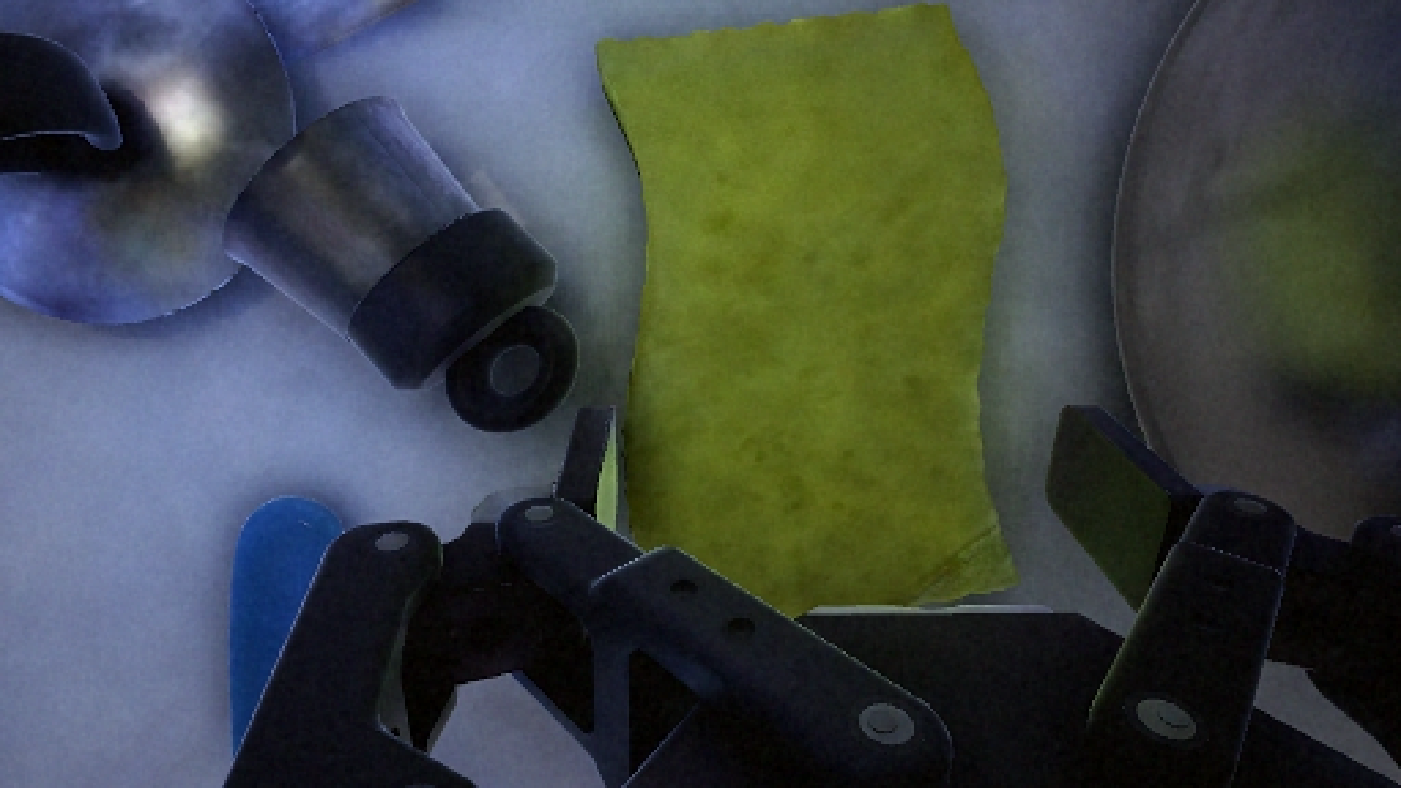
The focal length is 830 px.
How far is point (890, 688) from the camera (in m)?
0.079
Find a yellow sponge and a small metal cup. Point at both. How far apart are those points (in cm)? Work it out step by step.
Yellow sponge: pixel (833, 488), depth ≈ 15.9 cm
Small metal cup: pixel (400, 255), depth ≈ 14.3 cm
Gap across the image ≈ 8.7 cm
Depth gap = 15.9 − 14.3 = 1.6 cm
Straight-line distance = √(gap across the image² + depth gap²) = √(8.7² + 1.6²) = 8.8 cm
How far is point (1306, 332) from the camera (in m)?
0.128
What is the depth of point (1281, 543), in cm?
10.9
